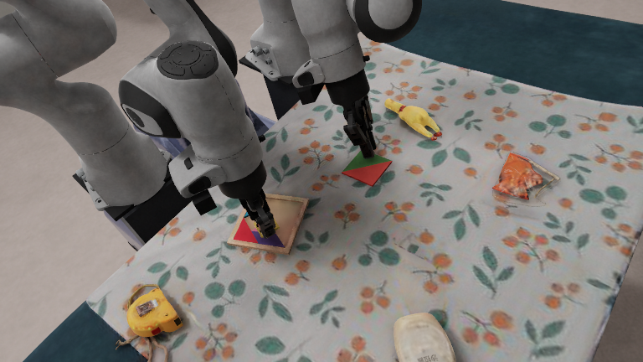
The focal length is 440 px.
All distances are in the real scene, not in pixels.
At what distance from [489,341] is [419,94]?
0.553 metres

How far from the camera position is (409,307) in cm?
66.7

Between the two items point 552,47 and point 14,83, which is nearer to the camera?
point 14,83

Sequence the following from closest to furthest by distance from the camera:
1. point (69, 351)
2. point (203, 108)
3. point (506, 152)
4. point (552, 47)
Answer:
point (203, 108) < point (69, 351) < point (506, 152) < point (552, 47)

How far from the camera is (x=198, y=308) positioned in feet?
2.386

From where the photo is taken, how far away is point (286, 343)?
0.664 meters

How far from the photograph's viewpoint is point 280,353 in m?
0.656

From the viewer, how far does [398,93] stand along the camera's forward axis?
0.997 meters

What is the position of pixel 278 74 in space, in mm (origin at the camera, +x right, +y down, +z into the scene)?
(-108, -264, 1110)

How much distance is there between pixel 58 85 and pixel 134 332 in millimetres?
433

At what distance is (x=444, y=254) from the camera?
715mm

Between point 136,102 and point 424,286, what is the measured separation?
0.485 metres

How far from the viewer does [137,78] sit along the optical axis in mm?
554

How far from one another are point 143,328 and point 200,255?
0.158 meters

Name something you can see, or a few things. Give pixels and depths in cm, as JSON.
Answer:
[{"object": "wooden tangram tray", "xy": [293, 214], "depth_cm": 81.9}, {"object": "yellow rubber chicken", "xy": [408, 114], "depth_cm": 90.2}, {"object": "orange snack bag", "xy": [518, 185], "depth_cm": 76.1}, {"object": "yellow tape measure", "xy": [151, 310], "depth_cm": 69.7}]

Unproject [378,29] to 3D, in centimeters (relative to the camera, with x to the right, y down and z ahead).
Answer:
(8.2, -22.0, 64.6)

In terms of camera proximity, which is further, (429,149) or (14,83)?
(429,149)

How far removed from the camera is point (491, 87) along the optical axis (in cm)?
95.7
